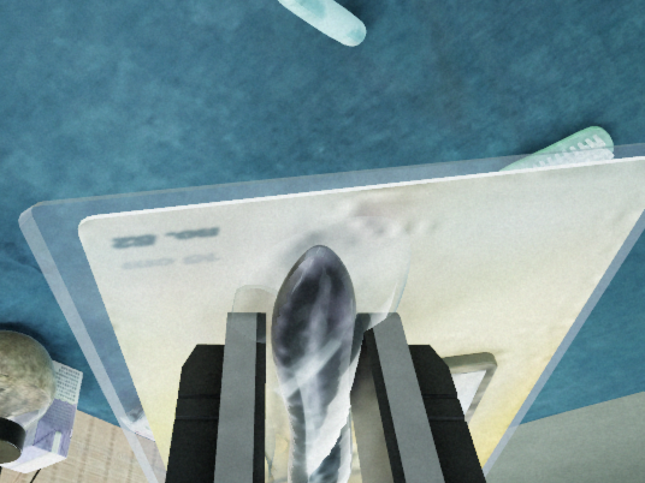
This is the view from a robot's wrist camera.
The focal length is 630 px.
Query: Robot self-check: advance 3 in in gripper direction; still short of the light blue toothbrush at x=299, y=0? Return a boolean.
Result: True
